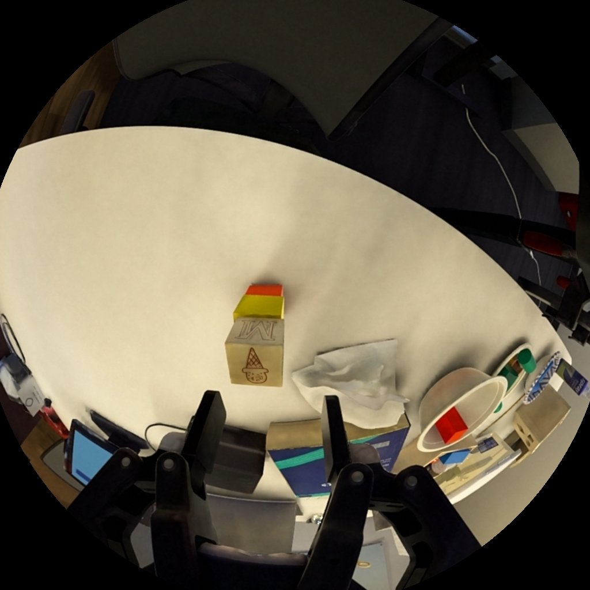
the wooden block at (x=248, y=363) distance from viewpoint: 11 centimeters
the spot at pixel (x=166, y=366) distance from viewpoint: 23 centimeters
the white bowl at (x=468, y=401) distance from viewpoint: 24 centimeters
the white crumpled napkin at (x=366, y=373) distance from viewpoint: 22 centimeters
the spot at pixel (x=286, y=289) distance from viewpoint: 19 centimeters
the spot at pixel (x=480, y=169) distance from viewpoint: 72 centimeters
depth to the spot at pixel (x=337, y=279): 19 centimeters
